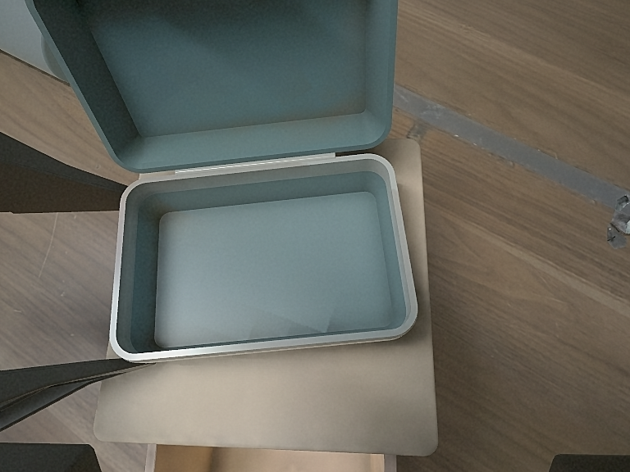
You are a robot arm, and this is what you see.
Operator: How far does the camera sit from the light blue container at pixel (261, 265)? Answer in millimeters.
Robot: The depth is 188 millimeters.
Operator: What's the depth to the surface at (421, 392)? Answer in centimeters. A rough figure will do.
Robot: Its depth is about 17 centimeters.
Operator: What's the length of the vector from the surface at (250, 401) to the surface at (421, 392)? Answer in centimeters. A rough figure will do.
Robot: It's about 7 centimeters.
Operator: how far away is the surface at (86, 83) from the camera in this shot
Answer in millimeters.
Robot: The surface at (86, 83) sits about 150 millimeters away.
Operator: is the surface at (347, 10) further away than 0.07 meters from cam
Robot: Yes.
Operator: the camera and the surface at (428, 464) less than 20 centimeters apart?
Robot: No.
